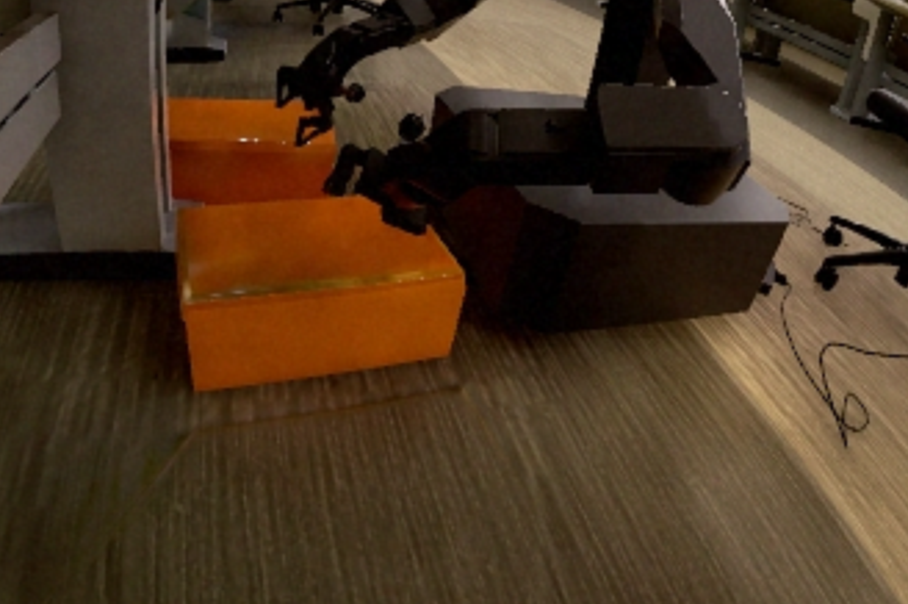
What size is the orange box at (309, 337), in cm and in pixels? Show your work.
Actual size ≈ 39.3 cm
Edges: (188, 352), (456, 319)
Size in the image = √((456 − 188)² + (352 − 319)²) = 270 px
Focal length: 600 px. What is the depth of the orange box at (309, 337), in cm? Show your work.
Depth = focal length × actual size / size in the image = 600 × 39.3 / 270 = 87.3 cm
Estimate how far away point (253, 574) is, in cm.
59.1
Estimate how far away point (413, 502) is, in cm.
70.0
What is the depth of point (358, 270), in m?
0.834
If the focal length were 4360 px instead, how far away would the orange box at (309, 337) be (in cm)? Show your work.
Depth = focal length × actual size / size in the image = 4360 × 39.3 / 270 = 634.6 cm
